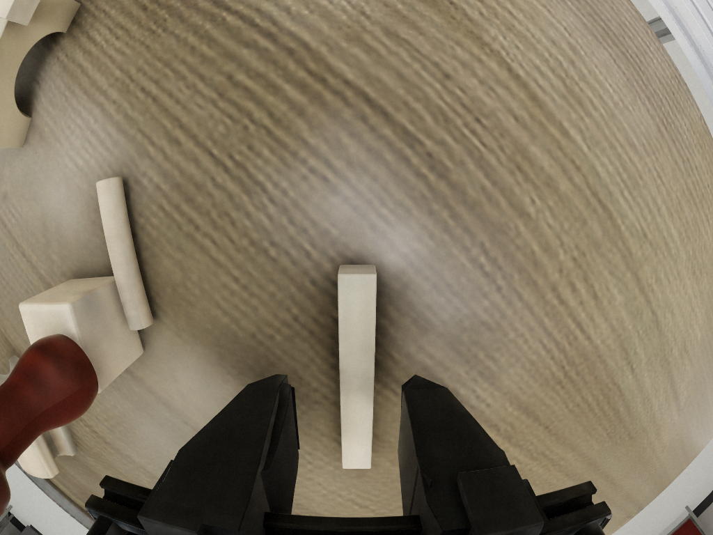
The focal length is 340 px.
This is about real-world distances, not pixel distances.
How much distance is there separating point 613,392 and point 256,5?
0.190 metres

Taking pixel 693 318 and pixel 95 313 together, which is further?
pixel 693 318

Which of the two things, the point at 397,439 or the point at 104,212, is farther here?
the point at 397,439

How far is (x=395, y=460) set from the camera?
0.372 feet

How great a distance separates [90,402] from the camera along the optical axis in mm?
68

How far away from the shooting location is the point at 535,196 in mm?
89

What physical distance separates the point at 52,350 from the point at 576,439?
0.623ft

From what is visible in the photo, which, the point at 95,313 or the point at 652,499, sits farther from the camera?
the point at 652,499

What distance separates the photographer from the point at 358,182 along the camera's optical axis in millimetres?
88

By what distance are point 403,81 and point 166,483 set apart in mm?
103

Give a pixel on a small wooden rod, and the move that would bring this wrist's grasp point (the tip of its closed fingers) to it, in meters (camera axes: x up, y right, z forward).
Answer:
(129, 299), offset (0.028, -0.068, 0.003)

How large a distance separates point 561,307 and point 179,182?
126 millimetres

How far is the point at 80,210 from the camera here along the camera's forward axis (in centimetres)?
8.9

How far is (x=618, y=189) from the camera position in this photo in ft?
0.286

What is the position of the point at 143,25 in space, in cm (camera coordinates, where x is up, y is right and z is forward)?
(7.8, -6.8, 7.4)

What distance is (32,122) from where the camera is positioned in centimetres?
8.0

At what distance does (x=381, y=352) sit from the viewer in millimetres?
101

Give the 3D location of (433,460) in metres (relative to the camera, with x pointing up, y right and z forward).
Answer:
(-0.034, 0.013, 0.052)
